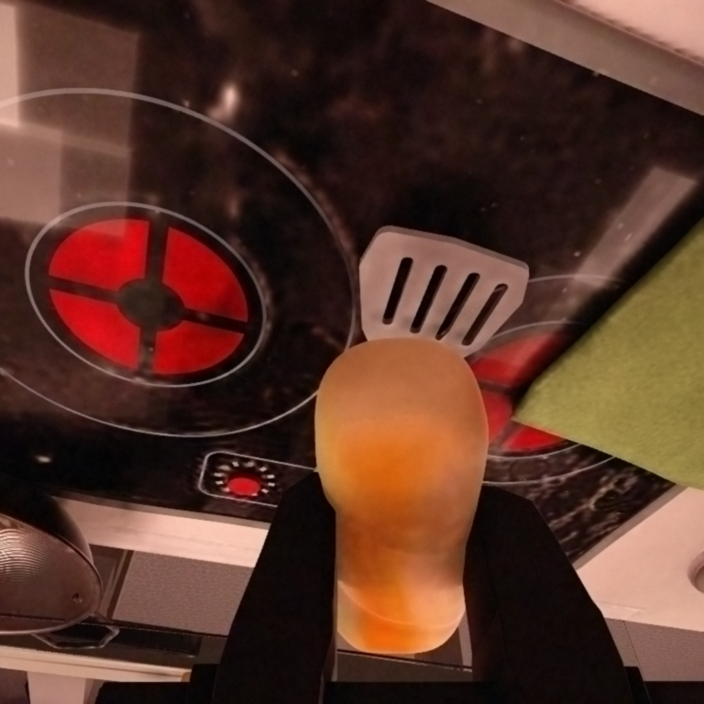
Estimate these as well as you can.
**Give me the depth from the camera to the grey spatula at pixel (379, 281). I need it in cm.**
around 12.0 cm

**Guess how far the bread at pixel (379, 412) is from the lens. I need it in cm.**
around 7.7 cm

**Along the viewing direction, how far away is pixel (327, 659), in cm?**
around 8.3 cm

